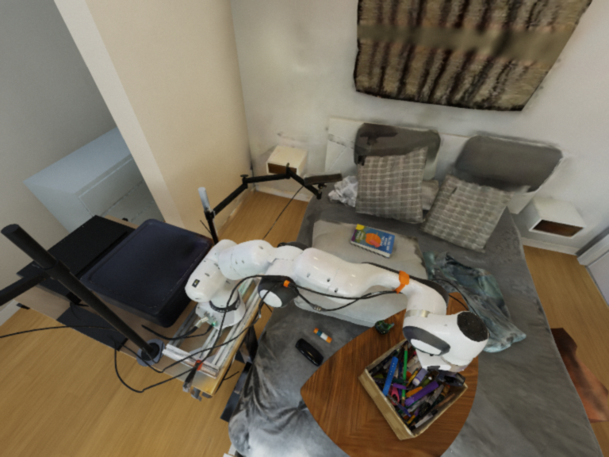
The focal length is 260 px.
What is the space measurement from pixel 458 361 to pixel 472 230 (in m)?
1.47

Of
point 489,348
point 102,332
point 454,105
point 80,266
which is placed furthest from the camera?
point 454,105

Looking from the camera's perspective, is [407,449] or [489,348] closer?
[407,449]

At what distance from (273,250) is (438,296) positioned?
1.537ft

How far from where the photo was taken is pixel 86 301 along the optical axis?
29.45 inches

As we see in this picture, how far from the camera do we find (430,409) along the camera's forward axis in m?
0.77

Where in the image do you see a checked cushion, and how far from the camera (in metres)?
(473, 218), 1.842 metres

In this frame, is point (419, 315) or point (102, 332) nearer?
point (419, 315)

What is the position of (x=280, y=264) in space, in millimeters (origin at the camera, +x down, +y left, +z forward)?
(101, 68, 731)

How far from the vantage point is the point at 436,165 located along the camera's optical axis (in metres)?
2.17

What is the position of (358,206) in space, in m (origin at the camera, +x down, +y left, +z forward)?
(-0.168, -0.413, 2.010)

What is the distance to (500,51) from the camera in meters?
1.66

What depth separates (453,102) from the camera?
1929 millimetres

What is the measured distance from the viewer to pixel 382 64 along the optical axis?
1.88 meters

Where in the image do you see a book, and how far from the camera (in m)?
(388,241), 1.553 m

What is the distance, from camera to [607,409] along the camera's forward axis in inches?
53.85

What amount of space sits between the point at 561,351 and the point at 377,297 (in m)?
1.24

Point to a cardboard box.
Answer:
(390, 416)

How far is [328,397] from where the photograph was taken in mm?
834

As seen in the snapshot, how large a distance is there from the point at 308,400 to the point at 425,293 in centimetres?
50.4
